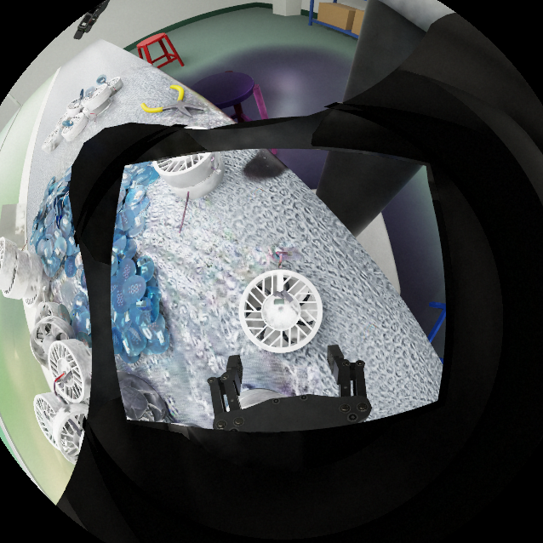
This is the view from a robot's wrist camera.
Input: Work out how far the point at (311,154) is from the white fan housing at (280,307). (in centimetres)
Output: 116.8
Input: Estimate the real-world distance between the point at (138,103) and the yellow handled pliers at (184,106). (in centimetres)
Output: 15.4
Input: Estimate the distance from the camera to the yellow handled pliers at (184,106). (in centimetres)
Output: 27.9
Input: The white fan housing at (280,307) or the point at (269,221): which one is farther away from the camera?
Output: point at (269,221)
Input: Is the point at (396,308) nearer the camera than the point at (311,154), or is it the reverse?
Output: point at (396,308)
Input: Please report the distance between the lens and the point at (150,296). (in centimetres)
Output: 21.2
